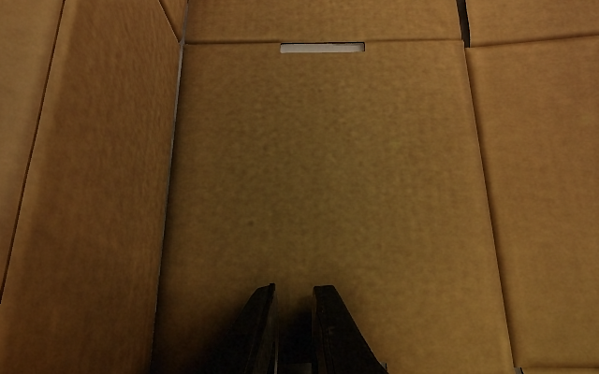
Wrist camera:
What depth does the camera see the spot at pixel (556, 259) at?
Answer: 111 millimetres
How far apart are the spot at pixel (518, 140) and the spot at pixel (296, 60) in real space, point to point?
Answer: 79 millimetres
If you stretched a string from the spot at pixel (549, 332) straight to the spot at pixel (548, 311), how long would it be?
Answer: 5 millimetres
